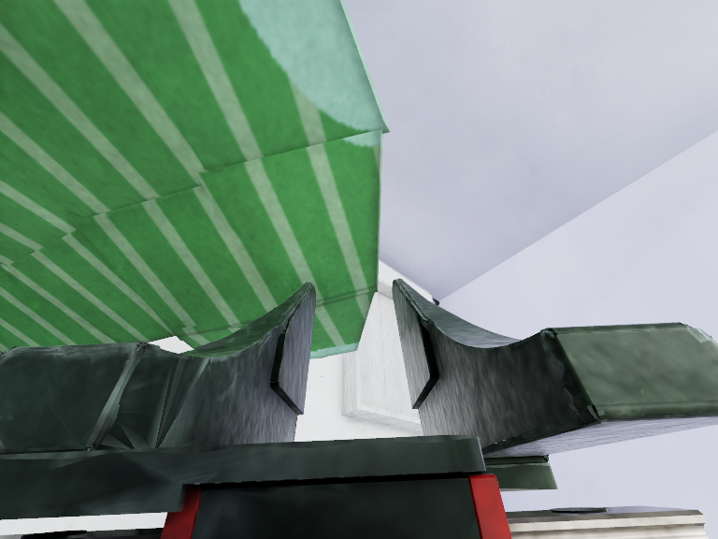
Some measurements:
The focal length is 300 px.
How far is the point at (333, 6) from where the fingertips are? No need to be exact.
10 centimetres

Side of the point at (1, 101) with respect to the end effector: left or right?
left

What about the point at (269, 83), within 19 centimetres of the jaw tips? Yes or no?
yes

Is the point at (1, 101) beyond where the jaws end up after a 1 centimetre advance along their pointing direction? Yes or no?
yes

